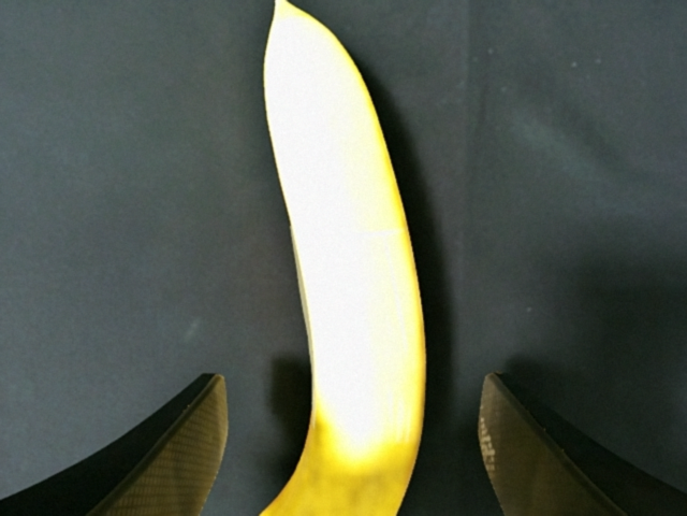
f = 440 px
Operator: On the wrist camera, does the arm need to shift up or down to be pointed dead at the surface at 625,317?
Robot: Up
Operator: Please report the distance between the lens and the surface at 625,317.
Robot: About 14.3 cm
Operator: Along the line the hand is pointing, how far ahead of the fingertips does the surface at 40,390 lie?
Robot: About 2.2 cm
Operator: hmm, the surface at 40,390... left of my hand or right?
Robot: Left
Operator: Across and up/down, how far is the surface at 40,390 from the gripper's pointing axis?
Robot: 10.7 cm left, 1.6 cm down
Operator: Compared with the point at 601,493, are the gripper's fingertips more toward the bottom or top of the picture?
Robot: Top
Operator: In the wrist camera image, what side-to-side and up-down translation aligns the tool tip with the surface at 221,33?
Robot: 4.1 cm left, 9.7 cm up
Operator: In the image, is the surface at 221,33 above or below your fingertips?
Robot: Above
